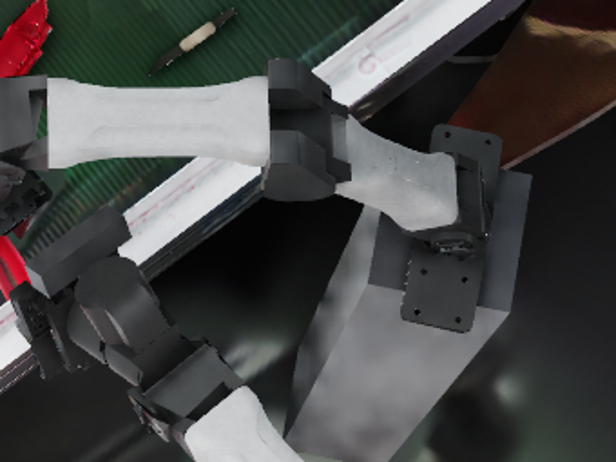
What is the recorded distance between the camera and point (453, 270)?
7.968ft

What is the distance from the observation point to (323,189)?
6.886 ft

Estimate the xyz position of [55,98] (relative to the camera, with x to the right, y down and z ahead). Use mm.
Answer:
(-203, -106, 2013)

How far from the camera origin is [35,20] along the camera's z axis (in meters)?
2.403

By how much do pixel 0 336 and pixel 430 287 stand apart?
414mm

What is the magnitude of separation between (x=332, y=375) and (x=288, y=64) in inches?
35.19

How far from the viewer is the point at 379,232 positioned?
244.0cm

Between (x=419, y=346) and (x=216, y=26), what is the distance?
45.4 cm

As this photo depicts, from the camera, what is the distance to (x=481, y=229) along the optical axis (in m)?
2.316

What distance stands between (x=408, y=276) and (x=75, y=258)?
453 mm

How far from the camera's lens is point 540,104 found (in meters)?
2.969

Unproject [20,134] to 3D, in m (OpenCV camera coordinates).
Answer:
(-0.230, -0.077, 2.005)

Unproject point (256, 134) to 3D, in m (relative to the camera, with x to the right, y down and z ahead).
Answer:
(-0.042, -0.077, 2.023)

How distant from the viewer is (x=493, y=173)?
2456mm

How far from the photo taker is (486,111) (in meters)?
2.955

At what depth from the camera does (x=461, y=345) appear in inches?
102.64
